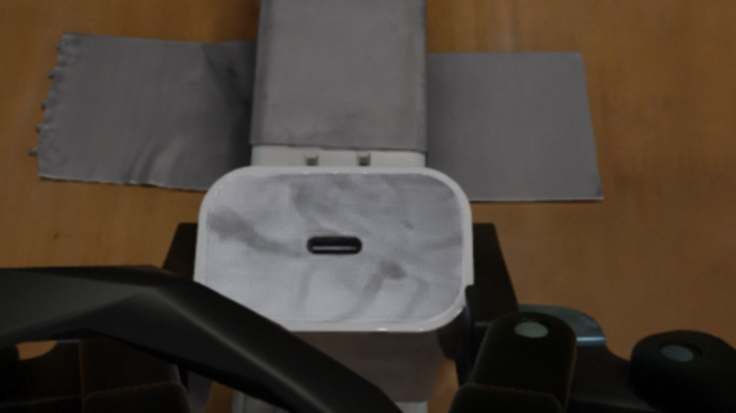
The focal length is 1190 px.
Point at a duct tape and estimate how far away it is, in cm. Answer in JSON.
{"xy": [360, 60], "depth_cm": 30.0}
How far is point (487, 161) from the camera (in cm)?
31.7
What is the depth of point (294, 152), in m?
0.29
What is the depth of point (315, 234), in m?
0.18
